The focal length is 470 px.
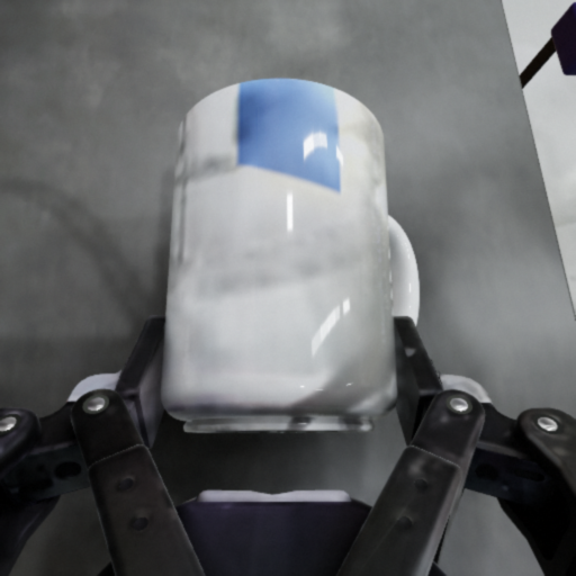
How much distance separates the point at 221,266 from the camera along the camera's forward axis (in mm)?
123

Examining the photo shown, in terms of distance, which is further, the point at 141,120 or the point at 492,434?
the point at 141,120

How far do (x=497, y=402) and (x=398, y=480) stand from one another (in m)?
0.140

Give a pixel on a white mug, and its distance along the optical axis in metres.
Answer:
(266, 253), 0.121 metres

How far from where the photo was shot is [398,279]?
19.4 centimetres

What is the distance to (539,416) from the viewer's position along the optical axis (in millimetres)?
106

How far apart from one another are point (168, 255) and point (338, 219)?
0.100m

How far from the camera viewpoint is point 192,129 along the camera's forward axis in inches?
5.72

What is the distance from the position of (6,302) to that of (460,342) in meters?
0.195

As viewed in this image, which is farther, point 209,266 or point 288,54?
point 288,54

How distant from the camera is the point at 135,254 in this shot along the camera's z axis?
201 mm

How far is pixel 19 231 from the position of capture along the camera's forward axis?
197 millimetres

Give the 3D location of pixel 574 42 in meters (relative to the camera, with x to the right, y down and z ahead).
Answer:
(0.278, -0.239, 0.452)

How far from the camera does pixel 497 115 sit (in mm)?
252

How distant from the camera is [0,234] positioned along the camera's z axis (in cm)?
19.5

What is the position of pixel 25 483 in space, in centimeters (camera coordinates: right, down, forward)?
(-6.0, 4.5, 10.7)

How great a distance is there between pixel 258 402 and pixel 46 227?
0.140 metres

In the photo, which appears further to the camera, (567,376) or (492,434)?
(567,376)
